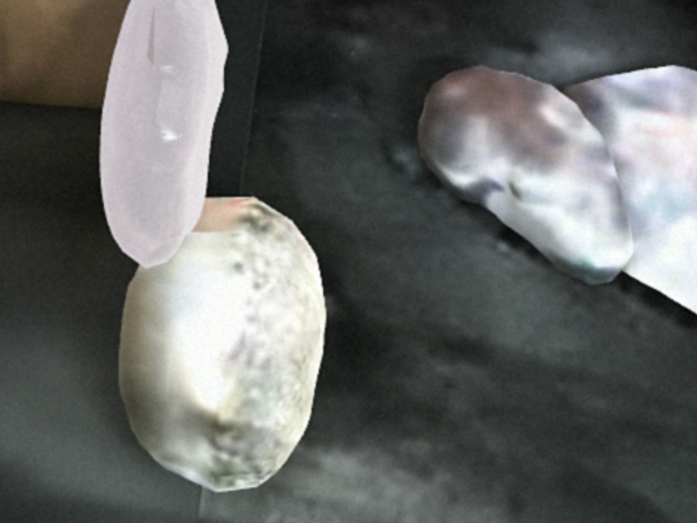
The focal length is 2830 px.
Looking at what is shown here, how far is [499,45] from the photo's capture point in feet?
3.087

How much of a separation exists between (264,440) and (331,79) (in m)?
0.162

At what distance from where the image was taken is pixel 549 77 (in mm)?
935

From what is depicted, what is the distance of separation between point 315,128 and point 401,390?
0.099m

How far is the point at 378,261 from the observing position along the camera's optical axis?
2.937 feet

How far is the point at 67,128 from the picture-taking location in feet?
2.996

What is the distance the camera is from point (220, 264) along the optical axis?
0.807m

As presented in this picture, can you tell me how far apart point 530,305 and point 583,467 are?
5.8 centimetres

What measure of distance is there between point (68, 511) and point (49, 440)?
0.025 m

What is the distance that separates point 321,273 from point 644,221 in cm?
10.4

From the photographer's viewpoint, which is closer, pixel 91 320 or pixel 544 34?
pixel 91 320

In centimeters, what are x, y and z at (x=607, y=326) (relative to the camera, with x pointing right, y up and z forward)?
(8.1, -2.0, 88.8)

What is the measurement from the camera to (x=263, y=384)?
31.79 inches

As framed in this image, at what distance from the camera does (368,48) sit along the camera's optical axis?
93.7 centimetres

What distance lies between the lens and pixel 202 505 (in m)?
0.848

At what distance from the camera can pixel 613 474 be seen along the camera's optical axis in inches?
33.93

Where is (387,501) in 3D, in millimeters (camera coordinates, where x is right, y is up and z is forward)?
(12, -72, 852)

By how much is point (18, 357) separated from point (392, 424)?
0.383 ft

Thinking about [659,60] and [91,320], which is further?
[659,60]

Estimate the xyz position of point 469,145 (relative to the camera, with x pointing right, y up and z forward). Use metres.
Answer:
(0.038, 0.037, 0.895)
